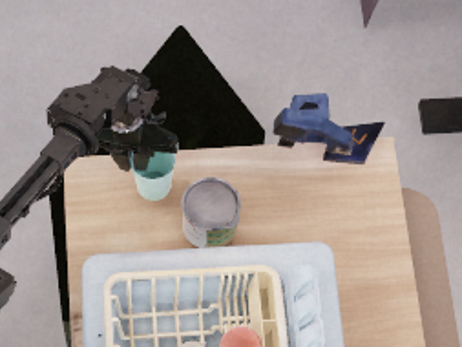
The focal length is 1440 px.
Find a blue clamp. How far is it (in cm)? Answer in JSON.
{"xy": [307, 110], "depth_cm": 164.7}
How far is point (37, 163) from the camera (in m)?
1.363
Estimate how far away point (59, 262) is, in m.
2.141
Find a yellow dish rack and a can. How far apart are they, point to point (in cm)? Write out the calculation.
Yellow dish rack: at (267, 296), depth ≈ 155.1 cm
Can: at (220, 238), depth ≈ 160.5 cm
Difference in the image plane ≈ 7.9 cm
Depth difference = 160.5 − 155.1 = 5.4 cm
Distance = √(difference in the image plane² + depth difference²) = √(7.9² + 5.4²) = 9.6 cm
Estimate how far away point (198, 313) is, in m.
1.551
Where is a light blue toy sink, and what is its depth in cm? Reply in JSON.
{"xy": [316, 313], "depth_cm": 149.5}
